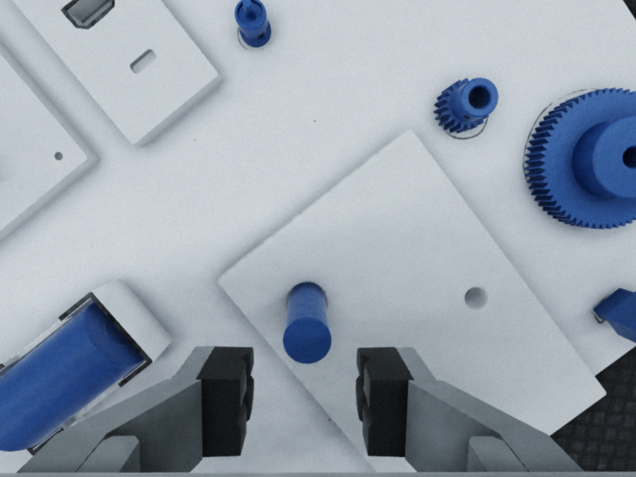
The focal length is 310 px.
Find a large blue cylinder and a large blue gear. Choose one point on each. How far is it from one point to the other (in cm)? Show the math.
Large blue cylinder: at (37, 392), depth ≈ 11.7 cm
Large blue gear: at (620, 165), depth ≈ 12.5 cm
Difference in the image plane ≈ 24.1 cm
Depth difference = 12.5 - 11.7 = 0.8 cm
Straight-line distance = √(difference in the image plane² + depth difference²) = √(24.1² + 0.8²) = 24.1 cm
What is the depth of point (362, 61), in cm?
14.0
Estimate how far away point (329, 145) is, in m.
0.142
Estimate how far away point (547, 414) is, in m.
0.141
